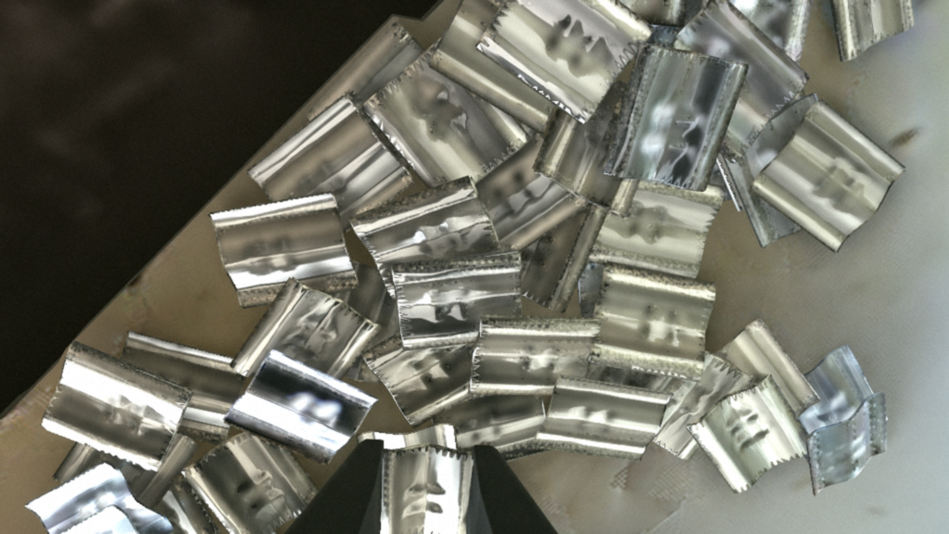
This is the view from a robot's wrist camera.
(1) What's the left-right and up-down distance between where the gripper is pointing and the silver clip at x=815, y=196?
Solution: Right by 5.5 cm, then up by 3.6 cm.
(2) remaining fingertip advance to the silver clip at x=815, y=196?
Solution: Around 1.6 cm.
